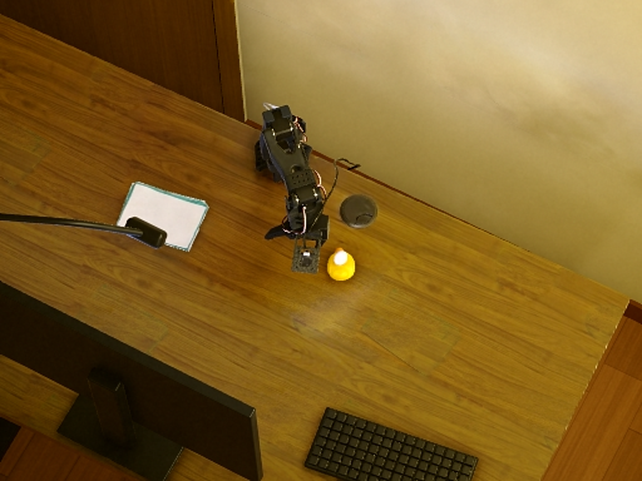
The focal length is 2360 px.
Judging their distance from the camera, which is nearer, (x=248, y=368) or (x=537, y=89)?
(x=248, y=368)

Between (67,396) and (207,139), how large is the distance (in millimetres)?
577

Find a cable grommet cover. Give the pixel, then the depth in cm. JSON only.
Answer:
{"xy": [349, 217], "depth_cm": 442.2}

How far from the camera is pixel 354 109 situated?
17.575ft

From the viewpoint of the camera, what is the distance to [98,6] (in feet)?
18.221

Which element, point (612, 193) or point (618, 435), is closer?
point (612, 193)

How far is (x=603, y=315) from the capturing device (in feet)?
14.214

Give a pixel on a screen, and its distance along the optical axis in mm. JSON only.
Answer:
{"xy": [119, 397], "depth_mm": 3995}

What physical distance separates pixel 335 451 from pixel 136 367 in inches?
19.74

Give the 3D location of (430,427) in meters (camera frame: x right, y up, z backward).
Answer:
(0.197, -0.337, -4.245)

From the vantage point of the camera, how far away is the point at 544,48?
469.0 cm

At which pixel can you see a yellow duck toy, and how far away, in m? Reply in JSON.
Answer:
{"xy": [336, 261], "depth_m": 4.321}

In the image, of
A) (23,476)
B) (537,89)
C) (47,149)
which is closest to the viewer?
(47,149)

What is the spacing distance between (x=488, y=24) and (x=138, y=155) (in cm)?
77.1

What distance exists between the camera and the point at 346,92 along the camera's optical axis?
5.300m

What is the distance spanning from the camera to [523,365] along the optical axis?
14.086ft

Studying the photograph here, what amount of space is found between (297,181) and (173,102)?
0.468 metres

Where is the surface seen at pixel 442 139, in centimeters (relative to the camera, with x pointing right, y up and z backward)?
(27.0, 22.5, -526.4)

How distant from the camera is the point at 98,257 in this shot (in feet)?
14.428

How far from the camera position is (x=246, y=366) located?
4.301 metres
